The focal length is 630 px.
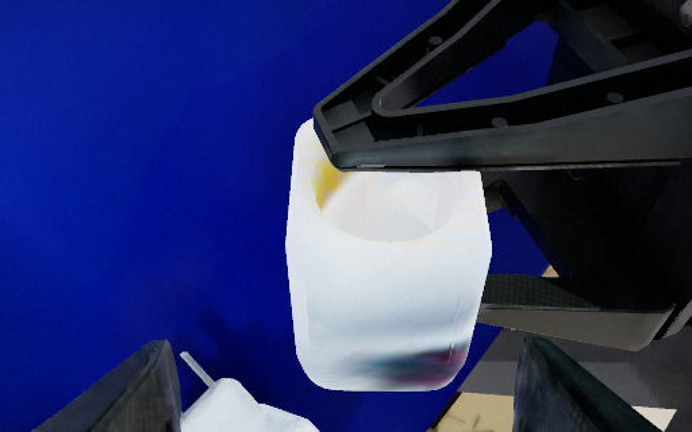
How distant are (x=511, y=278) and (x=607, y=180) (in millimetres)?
45

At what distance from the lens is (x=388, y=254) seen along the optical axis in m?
0.102

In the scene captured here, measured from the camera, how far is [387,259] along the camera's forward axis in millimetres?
101

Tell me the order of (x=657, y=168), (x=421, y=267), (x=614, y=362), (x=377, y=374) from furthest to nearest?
(x=614, y=362) → (x=657, y=168) → (x=377, y=374) → (x=421, y=267)

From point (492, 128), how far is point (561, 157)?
0.045 feet

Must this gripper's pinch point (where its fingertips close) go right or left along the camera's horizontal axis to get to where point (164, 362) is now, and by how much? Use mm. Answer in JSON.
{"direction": "left", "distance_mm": 27}

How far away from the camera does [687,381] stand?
40.2 cm

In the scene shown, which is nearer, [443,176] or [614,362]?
[443,176]

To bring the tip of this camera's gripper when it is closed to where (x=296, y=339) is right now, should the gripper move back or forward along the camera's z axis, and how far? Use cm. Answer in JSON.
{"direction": "forward", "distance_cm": 2.1}

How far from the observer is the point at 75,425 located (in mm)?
73

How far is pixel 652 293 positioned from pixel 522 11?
75 millimetres

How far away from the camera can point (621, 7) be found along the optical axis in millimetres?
131

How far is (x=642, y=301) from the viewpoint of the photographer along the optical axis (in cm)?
15.2

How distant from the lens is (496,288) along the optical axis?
0.496ft

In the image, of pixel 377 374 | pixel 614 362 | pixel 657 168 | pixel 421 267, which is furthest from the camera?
pixel 614 362

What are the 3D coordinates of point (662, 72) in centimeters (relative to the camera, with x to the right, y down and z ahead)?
(5.2, -2.4, 10.5)

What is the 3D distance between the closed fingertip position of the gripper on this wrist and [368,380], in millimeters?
26

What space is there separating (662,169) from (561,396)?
9.3 centimetres

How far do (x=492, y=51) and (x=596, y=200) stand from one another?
61mm

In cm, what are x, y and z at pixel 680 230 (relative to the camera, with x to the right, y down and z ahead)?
(7.6, 0.3, 14.4)

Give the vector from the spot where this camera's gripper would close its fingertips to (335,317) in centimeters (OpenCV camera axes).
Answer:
(-0.1, -0.8, 0.8)

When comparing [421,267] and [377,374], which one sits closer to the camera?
[421,267]

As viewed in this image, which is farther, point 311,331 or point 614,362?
point 614,362

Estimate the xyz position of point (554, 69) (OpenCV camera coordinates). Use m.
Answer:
(0.057, -0.040, 0.173)

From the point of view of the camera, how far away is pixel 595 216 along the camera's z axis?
0.553 ft

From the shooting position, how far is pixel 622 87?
0.107 meters
